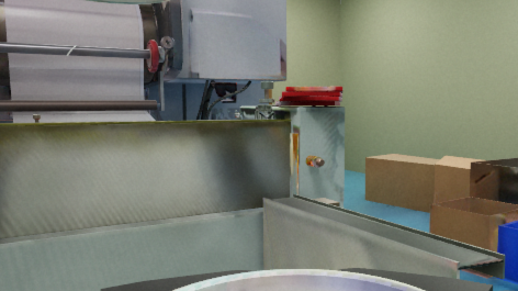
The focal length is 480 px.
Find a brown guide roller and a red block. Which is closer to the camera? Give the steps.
Brown guide roller: pixel (27, 105), depth ≈ 107.1 cm
Red block: pixel (311, 93), depth ≈ 60.9 cm
Comparison: 60.9 < 107.1
Answer: red block
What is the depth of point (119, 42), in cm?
119.5
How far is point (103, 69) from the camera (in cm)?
118.2
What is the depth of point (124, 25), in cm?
120.1
